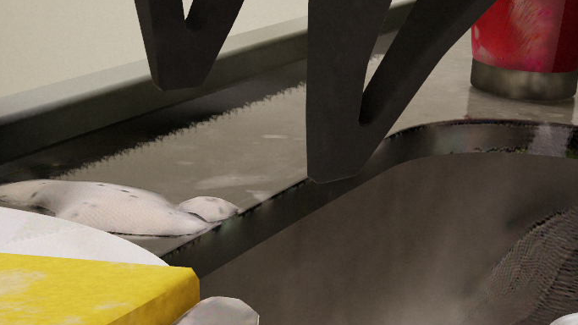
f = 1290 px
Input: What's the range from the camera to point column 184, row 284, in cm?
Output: 35.6 cm
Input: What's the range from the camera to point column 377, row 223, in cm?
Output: 71.7 cm
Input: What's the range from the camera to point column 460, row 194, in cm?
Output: 76.0 cm
